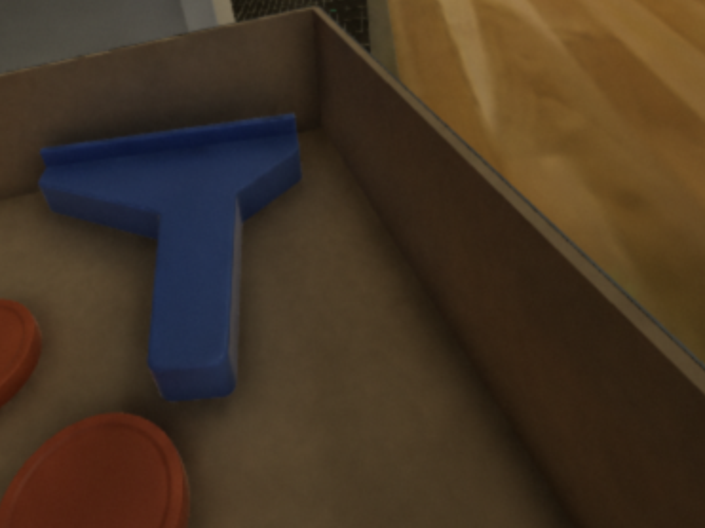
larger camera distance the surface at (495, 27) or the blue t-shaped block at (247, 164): the surface at (495, 27)
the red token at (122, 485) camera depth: 89 millimetres
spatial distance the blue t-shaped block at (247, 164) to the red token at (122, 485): 88 millimetres
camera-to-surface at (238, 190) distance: 137 millimetres
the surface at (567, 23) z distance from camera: 683 millimetres
